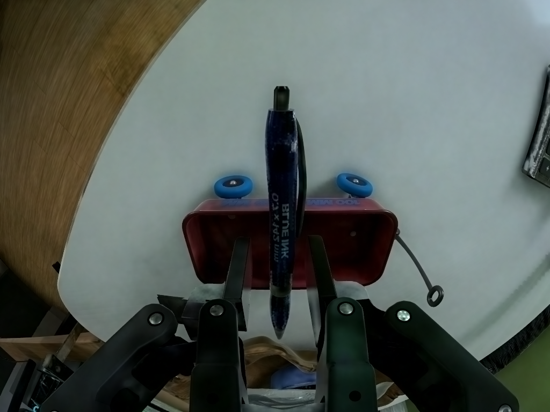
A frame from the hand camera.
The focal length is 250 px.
> Before I do anything, I need to know how wide the blue pen located at (285, 167) is.
0.014 metres.
